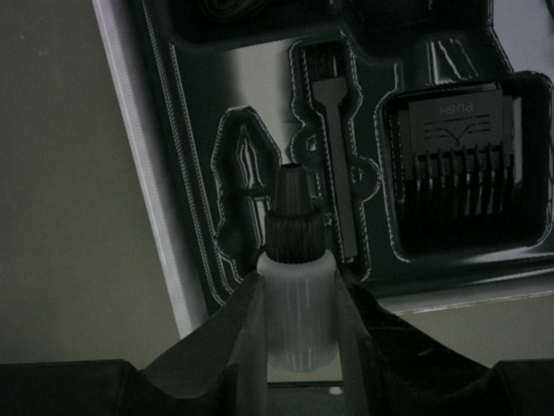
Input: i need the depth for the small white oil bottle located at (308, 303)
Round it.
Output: It's 0.14 metres away.
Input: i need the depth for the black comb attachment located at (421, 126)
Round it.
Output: It's 0.19 metres away.
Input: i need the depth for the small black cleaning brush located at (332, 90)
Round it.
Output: It's 0.18 metres away.
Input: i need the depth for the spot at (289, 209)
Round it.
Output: It's 0.13 metres away.
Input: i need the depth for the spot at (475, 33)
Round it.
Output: It's 0.18 metres away.
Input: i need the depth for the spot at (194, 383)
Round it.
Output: It's 0.07 metres away.
